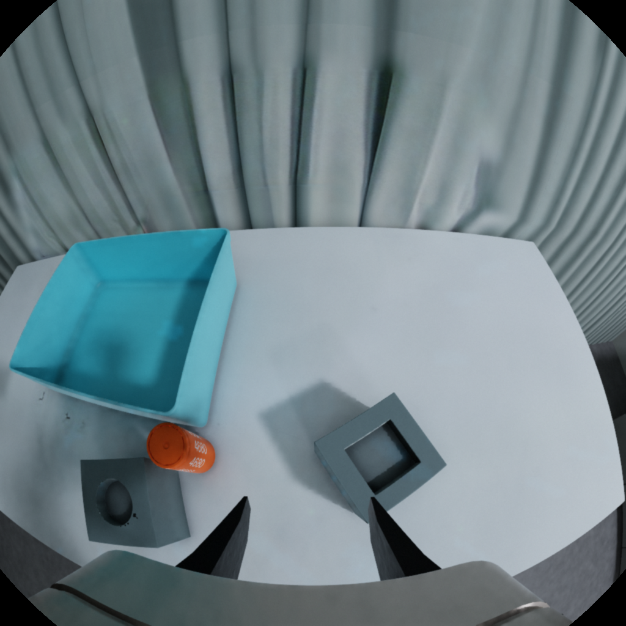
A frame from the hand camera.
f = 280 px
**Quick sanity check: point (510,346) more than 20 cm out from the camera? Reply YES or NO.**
YES

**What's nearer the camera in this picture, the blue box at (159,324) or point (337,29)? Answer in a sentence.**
Comparing how far the blue box at (159,324) and point (337,29) are from the camera, the nearer is point (337,29).

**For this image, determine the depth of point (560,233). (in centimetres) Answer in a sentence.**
The z-distance from the camera to point (560,233) is 49.5 cm.

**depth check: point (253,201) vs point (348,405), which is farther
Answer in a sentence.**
As for point (253,201) and point (348,405), the farther away is point (253,201).

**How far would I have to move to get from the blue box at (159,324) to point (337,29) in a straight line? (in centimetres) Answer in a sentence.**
The segment joining the blue box at (159,324) and point (337,29) has a length of 49.8 cm.

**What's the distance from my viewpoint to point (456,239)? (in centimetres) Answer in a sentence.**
The range from the camera to point (456,239) is 50.2 cm.

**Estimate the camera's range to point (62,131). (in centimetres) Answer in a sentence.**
From the viewpoint of this photo, point (62,131) is 27.4 cm away.

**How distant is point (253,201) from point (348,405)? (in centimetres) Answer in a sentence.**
The segment joining point (348,405) and point (253,201) has a length of 37.7 cm.

